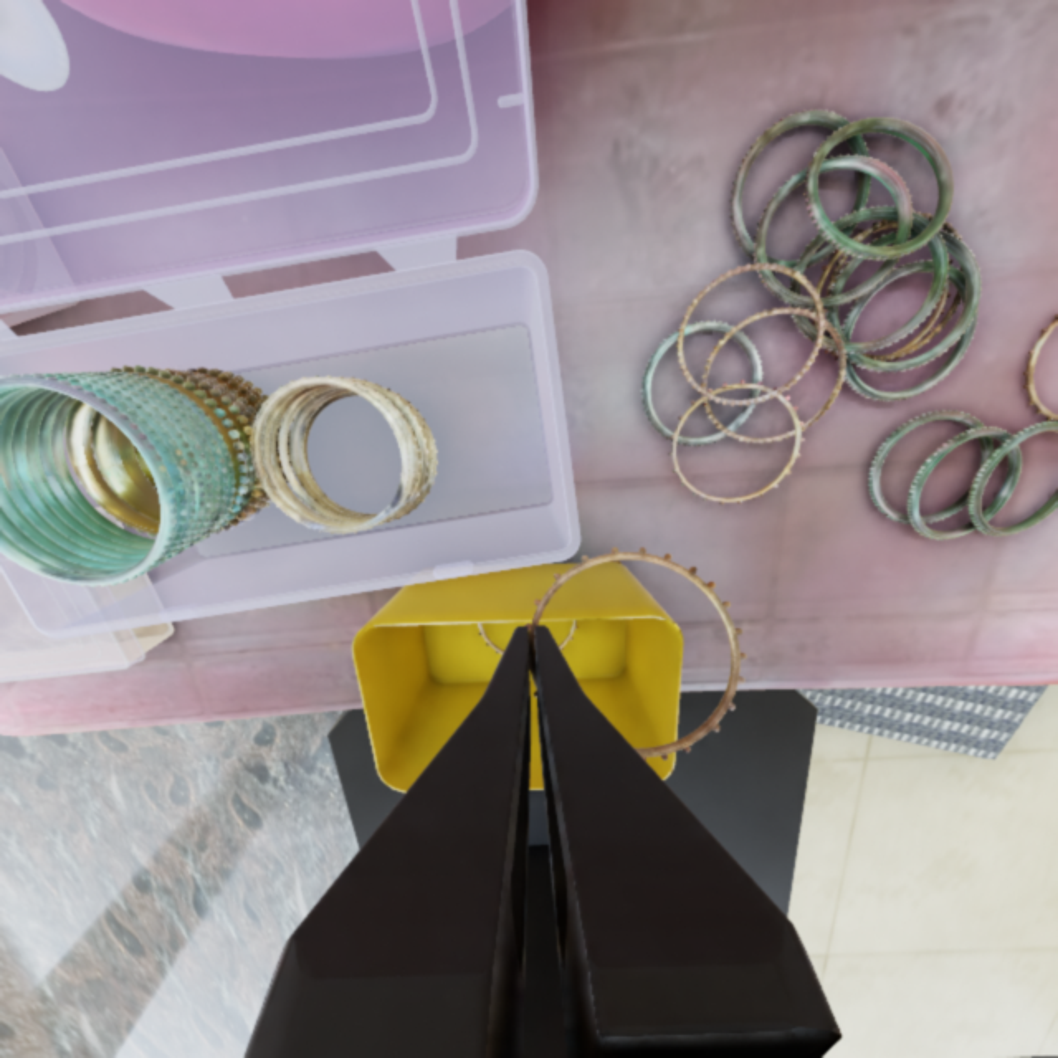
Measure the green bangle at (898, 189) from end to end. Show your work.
Real span: about 5.5 cm
Endpoints: (805, 189), (953, 189)
Apparent span = 953 - 805 = 148 px
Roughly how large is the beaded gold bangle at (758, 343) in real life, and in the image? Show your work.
Real span: about 5.5 cm
Endpoints: (712, 281), (790, 385)
Apparent span = sqrt((790 - 712)^2 + (385 - 281)^2) = 130 px
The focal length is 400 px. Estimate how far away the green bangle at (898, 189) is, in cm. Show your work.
Depth = focal length * real span / apparent span = 400 * 5.5 / 148 = 14.9 cm
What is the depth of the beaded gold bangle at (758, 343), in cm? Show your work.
Depth = focal length * real span / apparent span = 400 * 5.5 / 130 = 16.9 cm
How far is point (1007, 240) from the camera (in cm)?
16.9
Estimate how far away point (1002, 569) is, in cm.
21.1
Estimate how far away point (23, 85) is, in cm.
8.3
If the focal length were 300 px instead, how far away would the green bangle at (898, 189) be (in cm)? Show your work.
Depth = focal length * real span / apparent span = 300 * 5.5 / 148 = 11.1 cm
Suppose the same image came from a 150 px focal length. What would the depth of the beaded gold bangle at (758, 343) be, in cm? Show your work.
Depth = focal length * real span / apparent span = 150 * 5.5 / 130 = 6.3 cm
